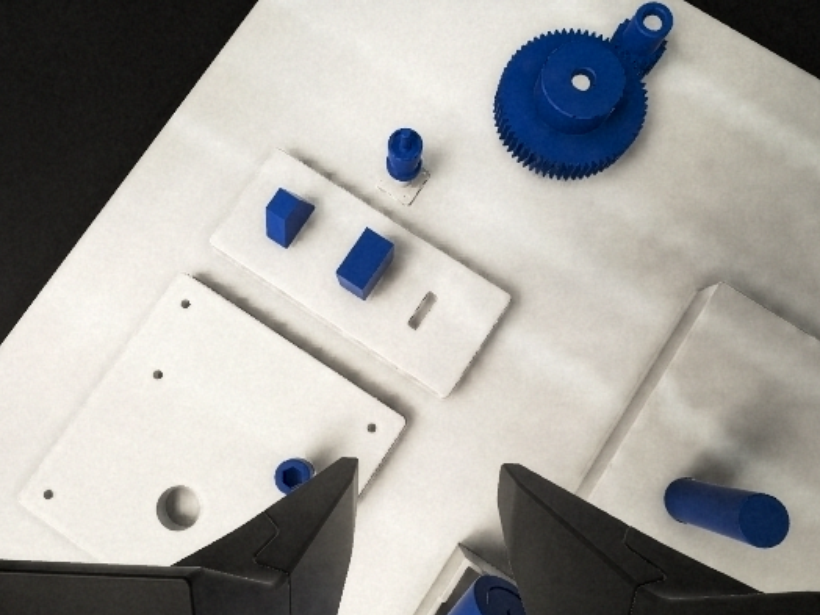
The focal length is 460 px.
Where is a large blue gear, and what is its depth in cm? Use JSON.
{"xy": [557, 146], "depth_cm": 19.1}
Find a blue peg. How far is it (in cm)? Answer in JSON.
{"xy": [715, 506], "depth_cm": 14.8}
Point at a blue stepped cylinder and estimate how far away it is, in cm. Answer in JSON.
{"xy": [404, 166], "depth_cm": 17.7}
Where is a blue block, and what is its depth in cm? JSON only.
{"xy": [288, 224], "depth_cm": 17.7}
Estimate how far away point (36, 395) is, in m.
0.191
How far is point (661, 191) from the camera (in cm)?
19.9
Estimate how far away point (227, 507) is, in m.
0.179
